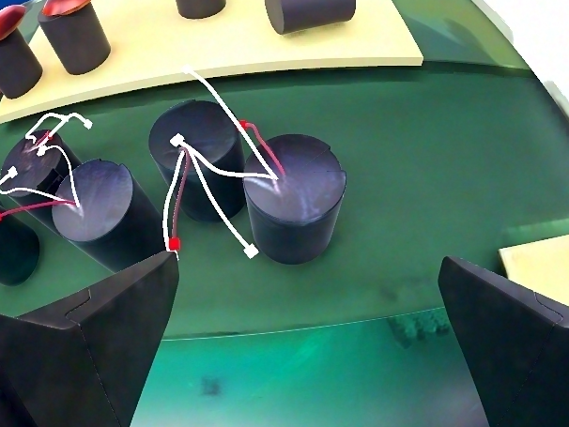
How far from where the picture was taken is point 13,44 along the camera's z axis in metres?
0.34

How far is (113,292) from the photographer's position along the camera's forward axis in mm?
72

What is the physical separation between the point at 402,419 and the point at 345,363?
0.232 ft

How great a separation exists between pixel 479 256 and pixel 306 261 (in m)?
0.18

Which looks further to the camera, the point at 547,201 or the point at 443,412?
the point at 547,201

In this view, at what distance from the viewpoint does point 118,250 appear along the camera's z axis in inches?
10.26

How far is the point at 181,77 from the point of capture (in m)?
0.40

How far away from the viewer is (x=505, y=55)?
1.481 ft

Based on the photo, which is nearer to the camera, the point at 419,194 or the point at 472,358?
the point at 472,358

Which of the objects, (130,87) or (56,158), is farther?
(130,87)

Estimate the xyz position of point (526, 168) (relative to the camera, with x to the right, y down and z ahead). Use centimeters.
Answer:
(31.0, -5.9, 38.2)

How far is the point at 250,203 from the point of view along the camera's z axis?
0.25 meters

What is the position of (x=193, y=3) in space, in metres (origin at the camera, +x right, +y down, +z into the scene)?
(-0.121, -0.291, 0.421)

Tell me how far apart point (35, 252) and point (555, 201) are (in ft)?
2.04

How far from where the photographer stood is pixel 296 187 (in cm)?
25.1

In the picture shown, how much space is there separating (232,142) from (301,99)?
0.606 ft

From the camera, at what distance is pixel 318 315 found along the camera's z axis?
0.31 m
